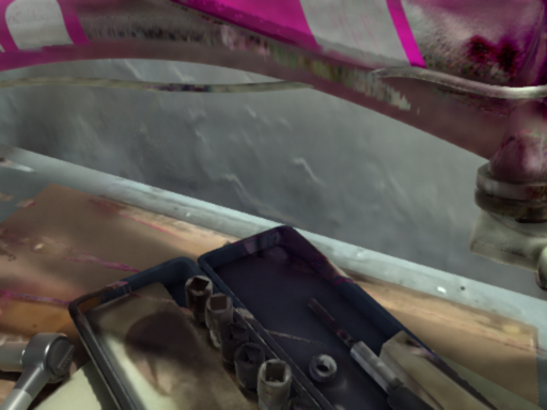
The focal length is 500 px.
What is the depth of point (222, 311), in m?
0.365
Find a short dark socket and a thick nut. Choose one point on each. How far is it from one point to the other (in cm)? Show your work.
Short dark socket: at (239, 335), depth ~ 37.3 cm
Thick nut: at (315, 373), depth ~ 36.4 cm
Difference across the image ~ 6.1 cm
Depth difference = 37.3 - 36.4 = 0.9 cm
Total distance = sqrt(difference across the image**2 + depth difference**2) = sqrt(6.1**2 + 0.9**2) = 6.2 cm
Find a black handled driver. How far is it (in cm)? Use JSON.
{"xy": [404, 399], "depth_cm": 34.0}
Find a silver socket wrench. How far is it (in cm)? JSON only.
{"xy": [41, 350], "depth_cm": 35.2}
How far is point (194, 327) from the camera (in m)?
0.400
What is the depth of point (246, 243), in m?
0.460
